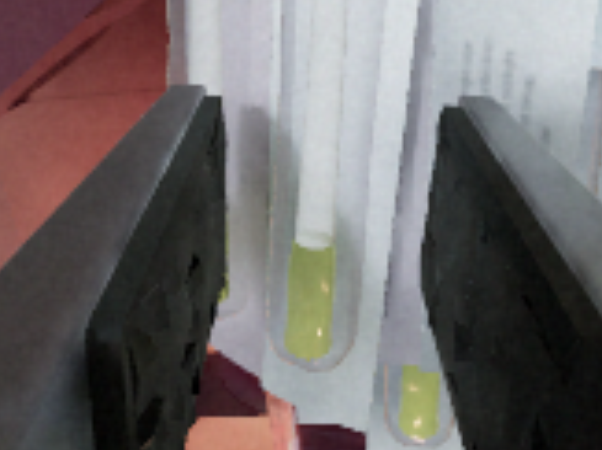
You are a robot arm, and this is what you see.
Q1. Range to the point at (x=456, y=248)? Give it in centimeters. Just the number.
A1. 6.4

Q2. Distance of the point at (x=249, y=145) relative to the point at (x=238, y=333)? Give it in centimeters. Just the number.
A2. 3.3

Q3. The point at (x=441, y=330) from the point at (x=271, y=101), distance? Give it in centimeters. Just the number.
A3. 3.7

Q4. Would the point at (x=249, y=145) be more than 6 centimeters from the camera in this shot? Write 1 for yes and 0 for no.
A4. 1

